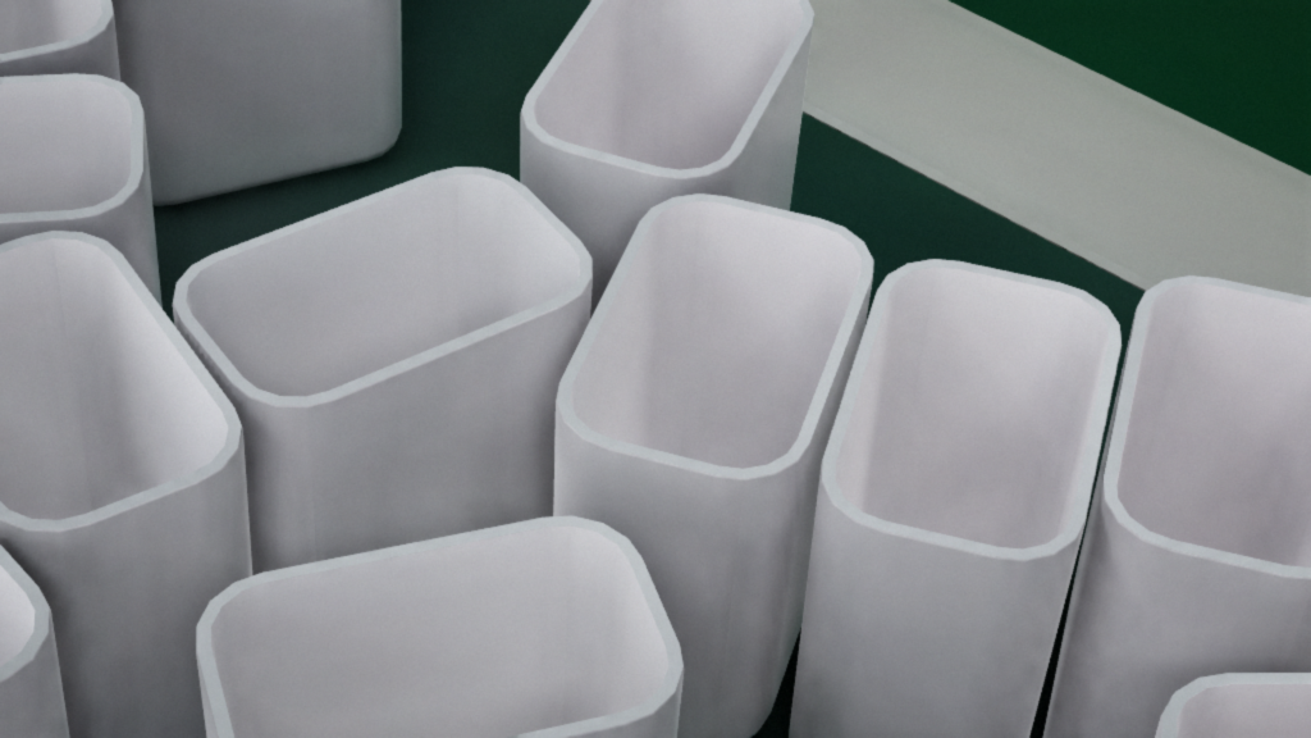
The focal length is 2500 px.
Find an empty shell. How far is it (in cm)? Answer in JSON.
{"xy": [940, 460], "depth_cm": 29.9}
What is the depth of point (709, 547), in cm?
26.1
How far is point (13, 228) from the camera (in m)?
0.28
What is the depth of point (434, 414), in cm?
27.0
